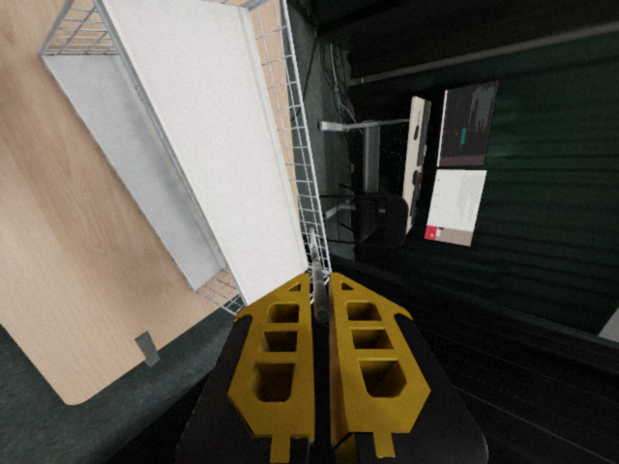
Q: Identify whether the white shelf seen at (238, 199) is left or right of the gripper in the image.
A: I'd say left.
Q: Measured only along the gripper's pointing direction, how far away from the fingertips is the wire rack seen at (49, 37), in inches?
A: 9.1 in ahead.
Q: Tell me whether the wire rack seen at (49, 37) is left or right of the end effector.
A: My answer: left.
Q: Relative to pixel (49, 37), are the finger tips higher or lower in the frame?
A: In the frame, the finger tips appear lower than pixel (49, 37).
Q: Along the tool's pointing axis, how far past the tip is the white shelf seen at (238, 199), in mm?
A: Something like 172 mm.
